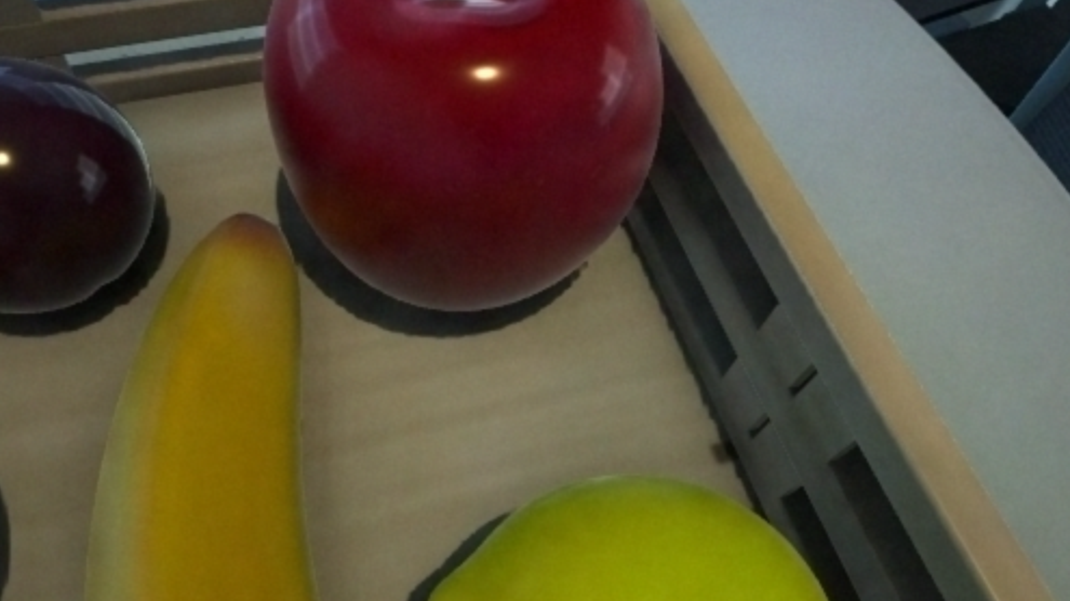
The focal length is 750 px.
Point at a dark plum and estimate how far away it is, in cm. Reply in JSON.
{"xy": [63, 176], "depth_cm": 13.7}
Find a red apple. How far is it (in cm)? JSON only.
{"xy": [474, 100], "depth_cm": 11.2}
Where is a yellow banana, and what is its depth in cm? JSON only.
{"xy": [208, 483], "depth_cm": 11.6}
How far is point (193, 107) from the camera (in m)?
0.20
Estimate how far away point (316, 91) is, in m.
0.12
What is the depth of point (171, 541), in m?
0.11
